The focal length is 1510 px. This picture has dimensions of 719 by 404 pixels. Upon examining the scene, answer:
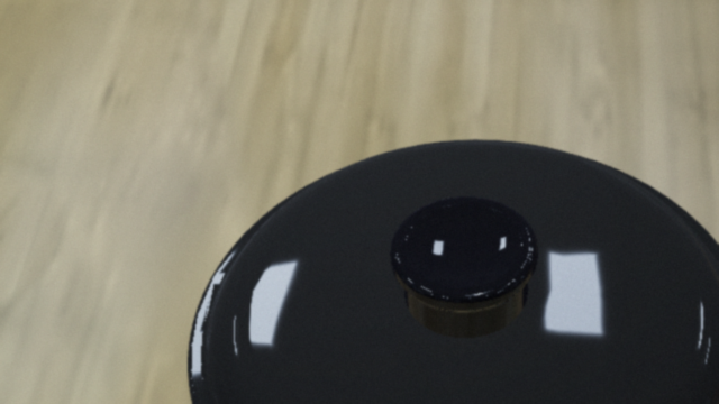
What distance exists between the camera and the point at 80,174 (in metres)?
0.380

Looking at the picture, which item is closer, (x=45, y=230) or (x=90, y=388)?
(x=90, y=388)

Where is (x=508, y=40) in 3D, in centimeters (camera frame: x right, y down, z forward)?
(4.0, -4.3, 40.4)

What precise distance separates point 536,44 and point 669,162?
5.6 centimetres

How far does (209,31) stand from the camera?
1.372 ft

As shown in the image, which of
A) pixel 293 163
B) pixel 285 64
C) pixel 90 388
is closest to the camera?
pixel 90 388

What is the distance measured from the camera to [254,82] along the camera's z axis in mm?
401

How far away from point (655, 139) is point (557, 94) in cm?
2.9

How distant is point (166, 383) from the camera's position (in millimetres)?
329

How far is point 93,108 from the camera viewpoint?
399mm

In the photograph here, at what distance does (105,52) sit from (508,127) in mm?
116

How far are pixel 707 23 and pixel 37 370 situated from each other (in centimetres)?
19.7

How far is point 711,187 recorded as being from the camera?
357mm

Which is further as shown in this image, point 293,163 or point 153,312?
point 293,163

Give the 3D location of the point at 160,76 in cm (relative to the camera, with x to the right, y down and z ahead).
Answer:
(-5.4, -3.4, 40.6)

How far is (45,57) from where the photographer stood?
416mm

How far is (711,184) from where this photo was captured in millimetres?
358

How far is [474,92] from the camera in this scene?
390 mm

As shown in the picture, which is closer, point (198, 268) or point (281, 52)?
point (198, 268)

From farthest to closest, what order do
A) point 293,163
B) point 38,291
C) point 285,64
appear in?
point 285,64, point 293,163, point 38,291

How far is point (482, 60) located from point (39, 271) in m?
0.128

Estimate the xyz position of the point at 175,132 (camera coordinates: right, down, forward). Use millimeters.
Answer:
(-47, -18, 389)

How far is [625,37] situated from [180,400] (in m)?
0.158
